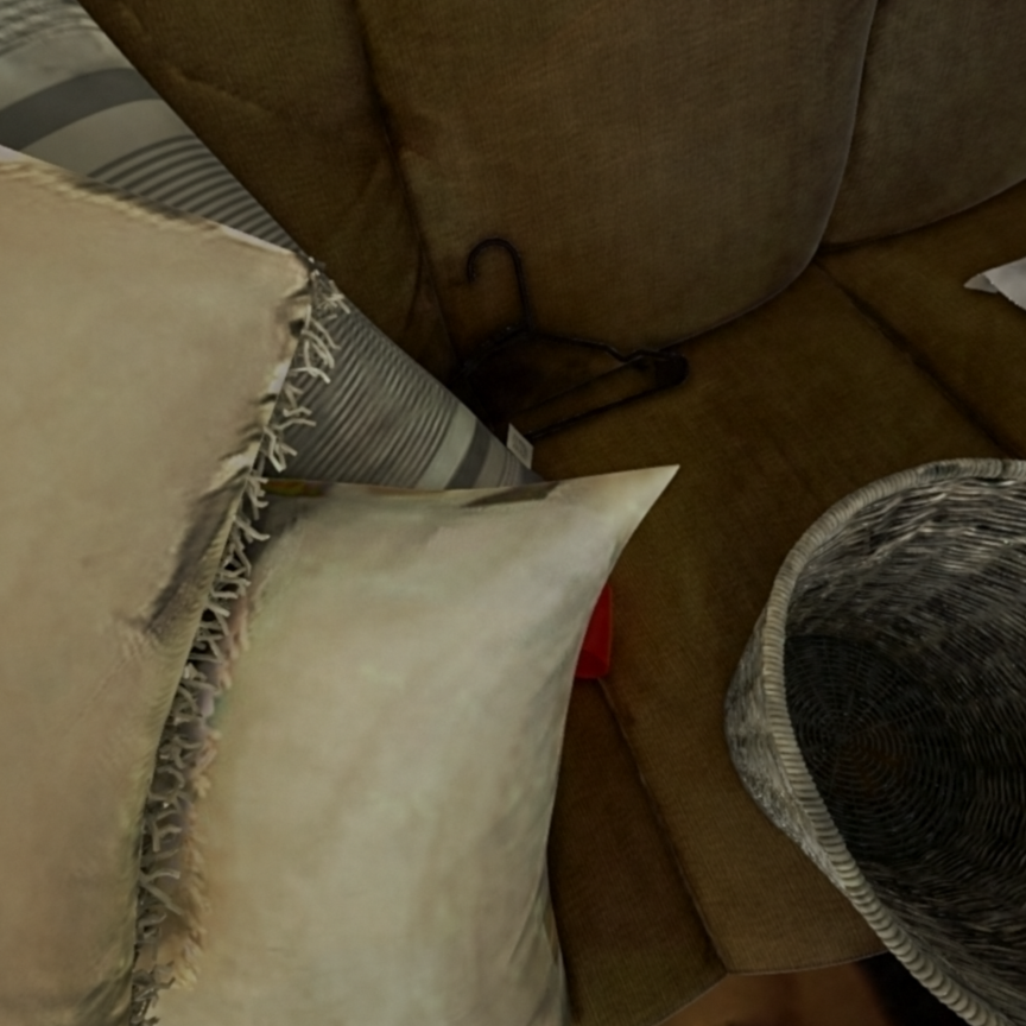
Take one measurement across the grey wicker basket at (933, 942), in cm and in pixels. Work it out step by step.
Physical size ≈ 22.8 cm
Opposite edges: (900, 472), (900, 959)
Size in pixels = 959 - 472 = 487 px
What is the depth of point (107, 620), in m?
0.209
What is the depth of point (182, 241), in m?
0.222
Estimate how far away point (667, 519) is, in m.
0.589
